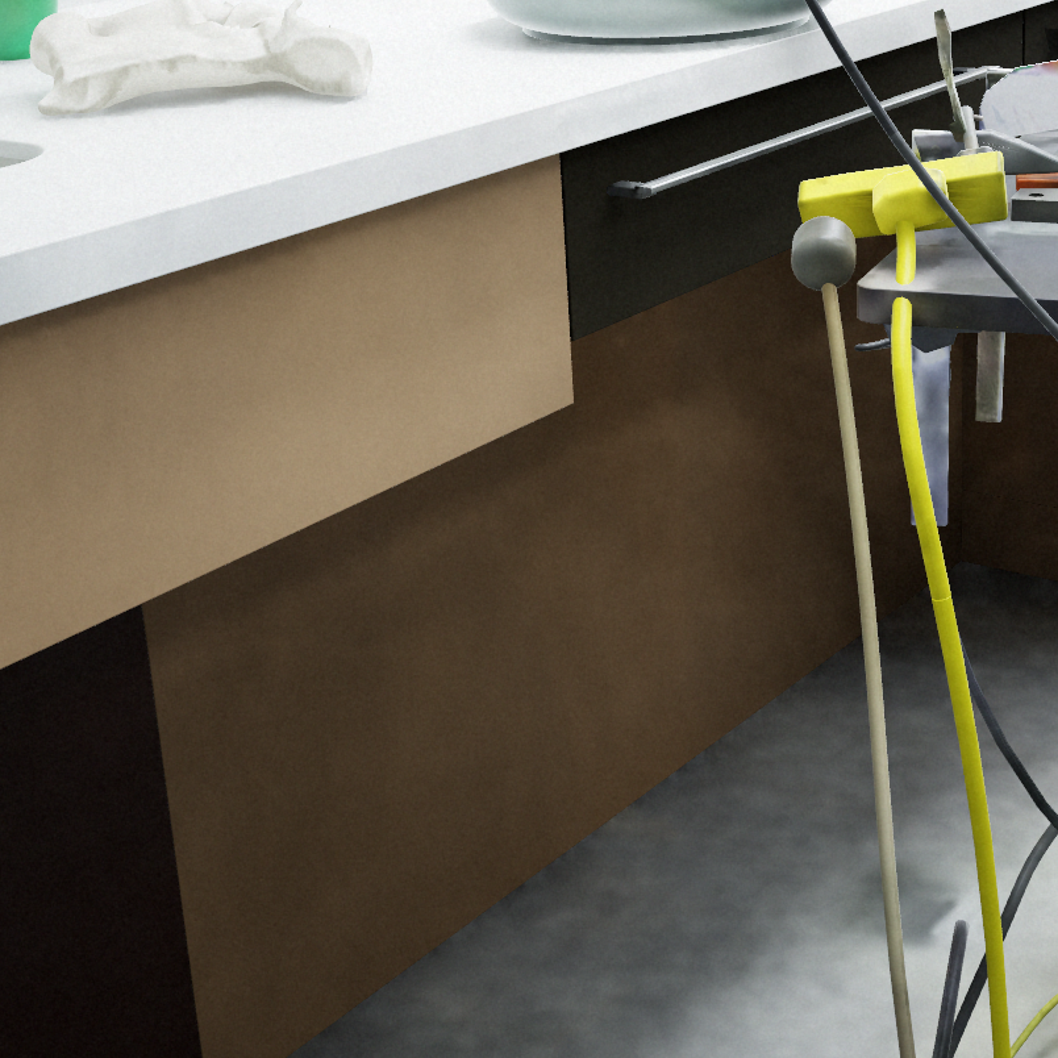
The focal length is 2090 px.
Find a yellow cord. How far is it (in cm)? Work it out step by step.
Position in the image: (933, 555)
Opposite edges: (896, 300), (936, 599)
Size in the image = √((936 - 896)² + (599 - 300)²) = 302 px
True size ≈ 15.3 cm
Depth = focal length × true size / size in the image = 2090 × 15.3 / 302 = 105.9 cm
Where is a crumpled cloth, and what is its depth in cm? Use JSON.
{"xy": [99, 58], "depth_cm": 116.1}
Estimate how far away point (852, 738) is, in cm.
226.9
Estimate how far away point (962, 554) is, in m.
2.72
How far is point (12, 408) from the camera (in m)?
0.91
